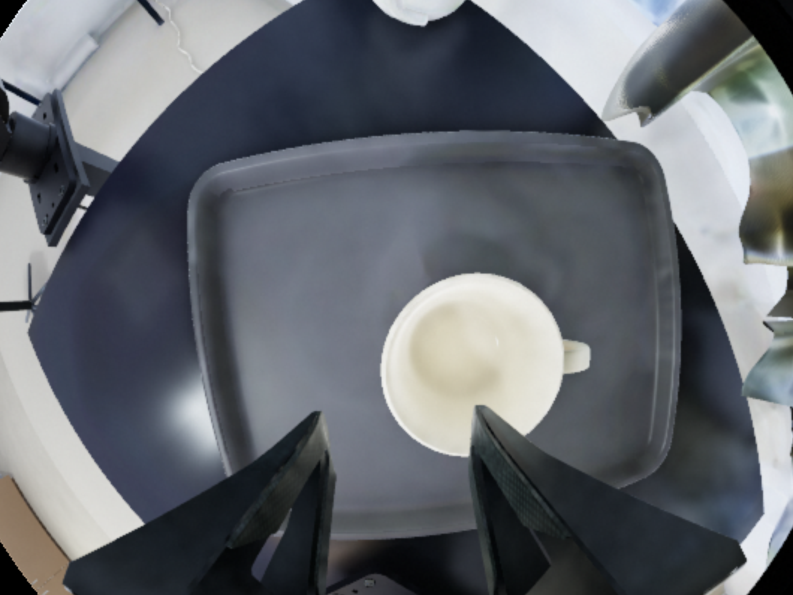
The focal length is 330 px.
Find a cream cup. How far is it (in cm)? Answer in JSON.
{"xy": [495, 338], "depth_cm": 20.6}
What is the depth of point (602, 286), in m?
0.217
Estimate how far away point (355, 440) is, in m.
0.212
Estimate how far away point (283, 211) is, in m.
0.209
